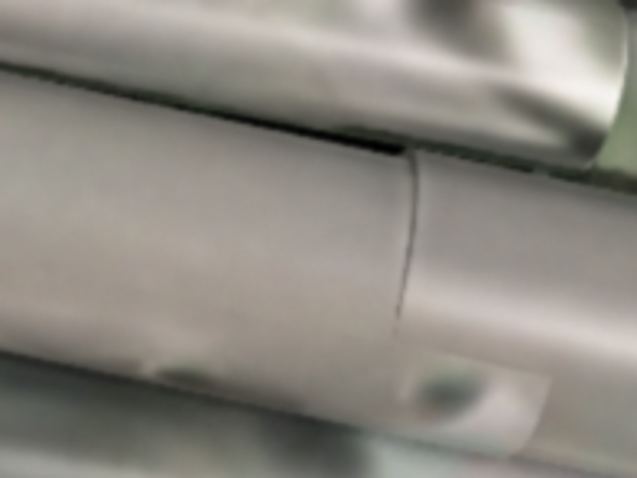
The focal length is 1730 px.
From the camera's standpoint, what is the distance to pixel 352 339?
5.90 inches

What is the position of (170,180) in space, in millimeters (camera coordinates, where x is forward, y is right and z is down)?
(148, -13, -5)

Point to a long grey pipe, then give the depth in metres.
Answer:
(154,255), 0.147 metres

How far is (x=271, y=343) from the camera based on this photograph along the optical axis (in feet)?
0.491

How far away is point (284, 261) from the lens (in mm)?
148

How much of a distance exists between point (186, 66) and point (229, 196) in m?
0.019

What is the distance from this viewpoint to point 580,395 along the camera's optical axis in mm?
153

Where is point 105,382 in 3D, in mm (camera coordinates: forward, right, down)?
(158, -19, 13)

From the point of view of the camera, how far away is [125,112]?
0.501 feet

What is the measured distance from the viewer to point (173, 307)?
0.148m

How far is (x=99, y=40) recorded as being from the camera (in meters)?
0.160

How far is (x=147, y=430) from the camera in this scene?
156 mm
